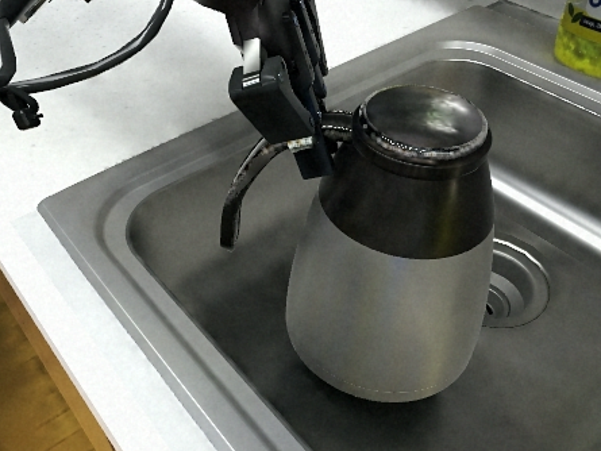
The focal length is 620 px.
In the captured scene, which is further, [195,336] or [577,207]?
[577,207]

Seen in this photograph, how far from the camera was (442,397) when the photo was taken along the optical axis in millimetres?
503

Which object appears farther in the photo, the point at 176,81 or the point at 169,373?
the point at 176,81

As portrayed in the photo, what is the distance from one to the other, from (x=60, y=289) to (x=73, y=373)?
0.231 ft

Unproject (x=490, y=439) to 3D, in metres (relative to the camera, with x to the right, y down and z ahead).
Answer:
(0.144, 0.162, 0.475)

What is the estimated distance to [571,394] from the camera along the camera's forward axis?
503 millimetres

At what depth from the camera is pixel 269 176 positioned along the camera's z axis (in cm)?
57.4

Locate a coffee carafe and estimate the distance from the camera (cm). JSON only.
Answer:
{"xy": [390, 301], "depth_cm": 39.0}

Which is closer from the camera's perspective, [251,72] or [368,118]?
[251,72]

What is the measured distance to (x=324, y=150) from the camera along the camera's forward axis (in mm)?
381

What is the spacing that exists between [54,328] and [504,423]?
1.116ft

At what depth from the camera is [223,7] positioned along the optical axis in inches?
12.20

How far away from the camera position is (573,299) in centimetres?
58.0

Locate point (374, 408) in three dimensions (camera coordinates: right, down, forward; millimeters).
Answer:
(58, 145, 493)

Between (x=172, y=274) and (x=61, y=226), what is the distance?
121 mm

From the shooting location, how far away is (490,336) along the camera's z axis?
1.801ft

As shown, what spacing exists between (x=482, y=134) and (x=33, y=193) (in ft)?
1.138

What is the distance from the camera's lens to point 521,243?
0.633 meters
